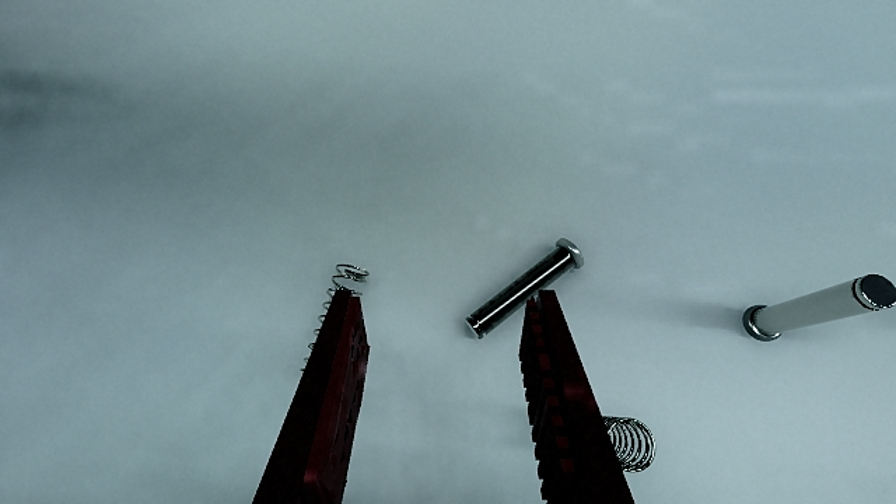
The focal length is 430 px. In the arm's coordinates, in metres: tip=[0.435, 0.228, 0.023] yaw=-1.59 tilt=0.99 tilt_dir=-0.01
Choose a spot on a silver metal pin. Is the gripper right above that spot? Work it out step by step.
Silver metal pin: at (814, 307)
Going straight down, the gripper lands at: (451, 360)
Error right in the picture ≈ 0.136 m
Error up in the picture ≈ 0.015 m
Picture right, in the arm's axes = (cos(yaw), sin(yaw)) = (cos(-1.59), sin(-1.59)) = (-0.019, -1.000)
Picture up, in the arm's axes = (-sin(yaw), cos(yaw)) = (1.000, -0.019)
Move = error right × picture right + error up × picture up = 0.136 × (-0.019, -1.000) + 0.015 × (1.000, -0.019) = (0.012, -0.136) m
New position = tip + move = (0.435, 0.228) + (0.012, -0.136) = (0.447, 0.092) m
Length of the move = √(0.012² + (-0.136)²) = 0.137 m
Lined up (within 0.02 m)? 0.137 ≥ 0.02, so no
